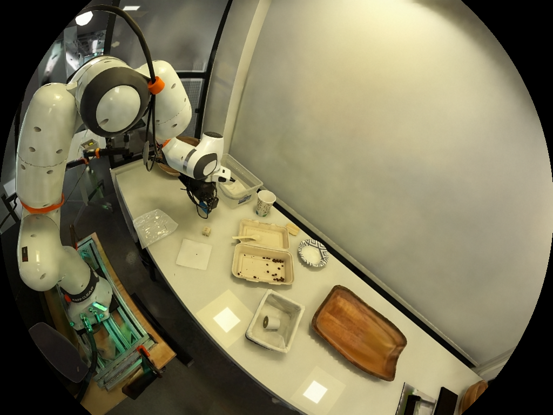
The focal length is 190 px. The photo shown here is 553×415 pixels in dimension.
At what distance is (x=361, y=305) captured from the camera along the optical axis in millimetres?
681

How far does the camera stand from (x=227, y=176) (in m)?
0.69

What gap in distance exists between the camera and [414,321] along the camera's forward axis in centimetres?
85.1

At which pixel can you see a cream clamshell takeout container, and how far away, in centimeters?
[256, 267], 73.7 centimeters

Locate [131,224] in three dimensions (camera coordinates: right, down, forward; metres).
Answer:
(-1.106, 0.130, 1.164)

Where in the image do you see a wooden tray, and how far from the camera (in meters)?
(352, 339), 0.588 meters

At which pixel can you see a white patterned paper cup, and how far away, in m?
(266,200), 0.965 m

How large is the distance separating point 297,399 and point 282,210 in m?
1.03

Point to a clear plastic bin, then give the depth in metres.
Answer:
(229, 164), 1.088 metres

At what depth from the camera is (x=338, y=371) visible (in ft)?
1.60

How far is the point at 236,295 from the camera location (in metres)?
0.63

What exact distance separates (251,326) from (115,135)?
1.839 feet

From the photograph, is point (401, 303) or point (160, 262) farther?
point (401, 303)

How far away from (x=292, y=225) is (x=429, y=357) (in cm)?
107.5

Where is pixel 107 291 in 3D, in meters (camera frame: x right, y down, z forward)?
(-0.531, 0.264, 0.393)

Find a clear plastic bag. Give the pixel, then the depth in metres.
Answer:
(160, 226), 0.691 metres

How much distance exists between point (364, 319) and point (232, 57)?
145.2 cm

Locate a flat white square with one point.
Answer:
[196,252]

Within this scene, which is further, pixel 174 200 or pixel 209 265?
pixel 174 200

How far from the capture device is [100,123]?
6.07 inches

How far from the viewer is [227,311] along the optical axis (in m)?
0.57

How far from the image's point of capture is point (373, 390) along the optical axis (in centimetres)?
42.8
